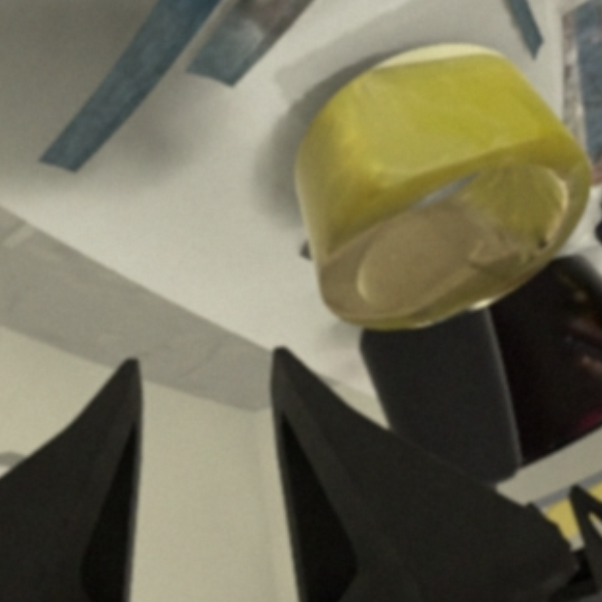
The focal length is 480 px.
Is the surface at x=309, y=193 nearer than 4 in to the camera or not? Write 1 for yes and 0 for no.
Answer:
0
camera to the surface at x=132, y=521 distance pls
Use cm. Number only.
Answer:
9.1
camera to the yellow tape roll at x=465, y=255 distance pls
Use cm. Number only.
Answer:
18.8
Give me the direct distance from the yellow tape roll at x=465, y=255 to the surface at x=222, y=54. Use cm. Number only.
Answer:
12.3
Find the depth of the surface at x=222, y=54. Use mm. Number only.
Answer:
115
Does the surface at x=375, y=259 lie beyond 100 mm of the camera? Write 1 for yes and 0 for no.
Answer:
1
